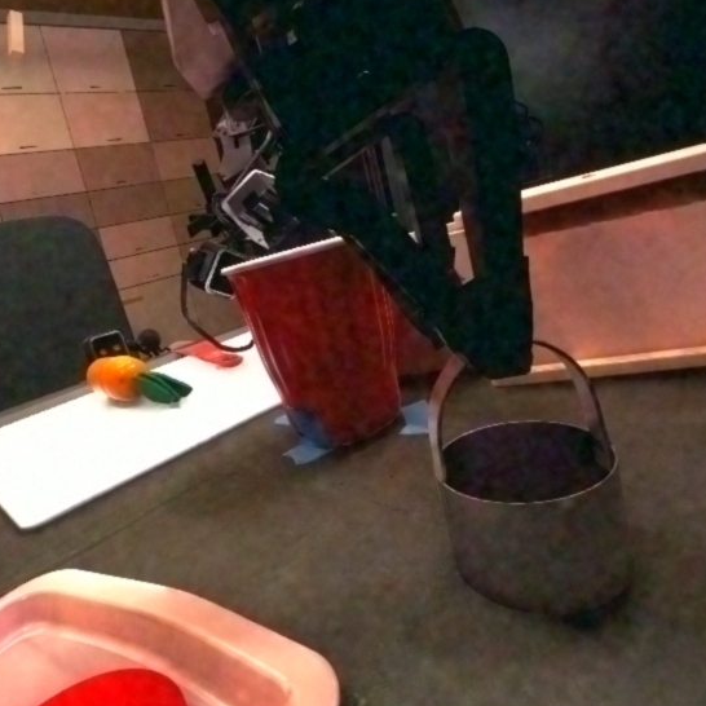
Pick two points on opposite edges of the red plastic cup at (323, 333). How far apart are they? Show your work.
Actual size ≈ 11.2 cm
Endpoints: (294, 248), (360, 440)
Size in pixels = √((360 - 294)² + (440 - 248)²) = 203 px
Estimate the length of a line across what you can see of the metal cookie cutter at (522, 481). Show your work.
Actual size ≈ 5.6 cm
Endpoints: (440, 500), (618, 460)
Size in pixels = √((618 - 440)² + (500 - 460)²) = 182 px
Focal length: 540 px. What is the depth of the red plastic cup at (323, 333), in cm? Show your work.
Depth = focal length · actual size / size in pixels = 540 · 11.2 / 203 = 29.8 cm
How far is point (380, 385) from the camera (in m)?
0.300
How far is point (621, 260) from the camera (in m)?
0.294
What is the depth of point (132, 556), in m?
0.239
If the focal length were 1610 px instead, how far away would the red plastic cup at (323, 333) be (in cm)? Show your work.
Depth = focal length · actual size / size in pixels = 1610 · 11.2 / 203 = 88.8 cm
